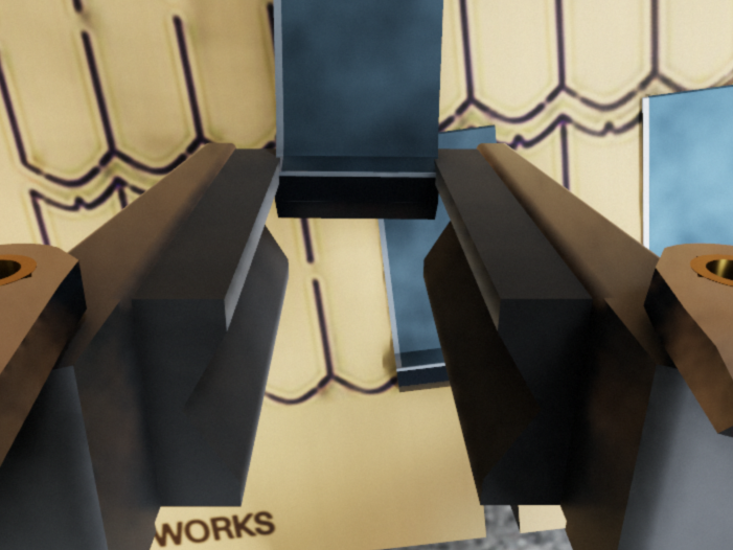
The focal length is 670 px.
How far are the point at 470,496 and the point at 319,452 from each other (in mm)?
35

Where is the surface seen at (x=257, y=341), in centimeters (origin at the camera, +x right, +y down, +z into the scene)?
(-1.3, 0.8, 8.1)

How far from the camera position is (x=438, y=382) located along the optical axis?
0.448ft

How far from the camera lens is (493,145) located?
10.1 cm

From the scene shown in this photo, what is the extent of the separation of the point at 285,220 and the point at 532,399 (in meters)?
0.08

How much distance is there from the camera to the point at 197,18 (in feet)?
0.39

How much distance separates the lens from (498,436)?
6.3 cm

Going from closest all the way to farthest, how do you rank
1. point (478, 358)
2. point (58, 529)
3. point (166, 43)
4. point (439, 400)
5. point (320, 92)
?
point (58, 529), point (478, 358), point (320, 92), point (166, 43), point (439, 400)

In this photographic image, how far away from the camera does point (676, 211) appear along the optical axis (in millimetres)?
130

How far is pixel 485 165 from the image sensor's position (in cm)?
9.4

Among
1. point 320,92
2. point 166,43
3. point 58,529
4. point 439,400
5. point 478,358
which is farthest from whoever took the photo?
point 439,400

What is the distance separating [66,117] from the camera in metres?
0.12

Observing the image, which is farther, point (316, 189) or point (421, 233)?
point (421, 233)

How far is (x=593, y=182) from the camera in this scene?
5.08 inches

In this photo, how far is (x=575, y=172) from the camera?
0.421 ft

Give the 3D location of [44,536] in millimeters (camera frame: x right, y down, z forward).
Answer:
(-23, 18, 47)

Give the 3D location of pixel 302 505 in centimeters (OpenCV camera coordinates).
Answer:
(-1.4, 5.2, 15.0)

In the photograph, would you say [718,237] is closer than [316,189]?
No

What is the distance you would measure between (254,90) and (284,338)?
0.05 metres

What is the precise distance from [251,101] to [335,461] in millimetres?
78

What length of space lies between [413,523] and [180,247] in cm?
10.9

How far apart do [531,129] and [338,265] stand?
4.5cm

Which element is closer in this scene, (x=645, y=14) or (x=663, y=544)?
(x=663, y=544)
